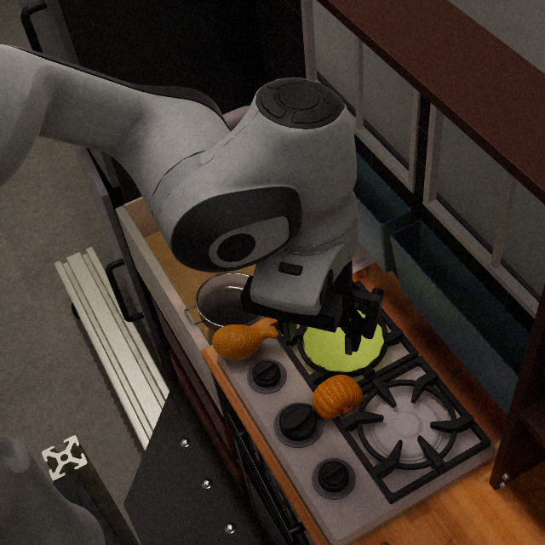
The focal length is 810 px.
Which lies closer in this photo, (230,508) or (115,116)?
(115,116)

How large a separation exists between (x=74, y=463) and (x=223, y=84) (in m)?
0.618

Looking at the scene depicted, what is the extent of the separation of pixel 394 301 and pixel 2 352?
1.078 meters

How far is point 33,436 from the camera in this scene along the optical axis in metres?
1.715

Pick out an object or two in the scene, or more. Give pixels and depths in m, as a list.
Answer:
- knob (295, 424): 1.000 m
- orange pumpkin (329, 400): 0.999 m
- orange brown chicken drumstick (248, 337): 1.066 m

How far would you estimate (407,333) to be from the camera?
1111mm

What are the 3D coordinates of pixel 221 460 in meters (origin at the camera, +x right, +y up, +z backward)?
(-0.103, -0.381, -1.641)

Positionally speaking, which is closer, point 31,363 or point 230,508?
point 230,508

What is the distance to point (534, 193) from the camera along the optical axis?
622mm

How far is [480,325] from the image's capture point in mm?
992

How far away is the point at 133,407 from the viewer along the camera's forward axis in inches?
61.44

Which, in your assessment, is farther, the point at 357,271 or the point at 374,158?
the point at 357,271

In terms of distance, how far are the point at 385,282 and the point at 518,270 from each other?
0.676 metres

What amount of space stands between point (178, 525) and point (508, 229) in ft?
2.946

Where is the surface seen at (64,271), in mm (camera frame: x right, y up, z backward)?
(-462, 3, -1792)

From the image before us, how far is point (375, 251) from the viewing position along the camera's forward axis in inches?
43.29

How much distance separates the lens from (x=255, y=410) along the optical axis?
1.043 m

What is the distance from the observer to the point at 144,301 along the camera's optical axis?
1.536 m
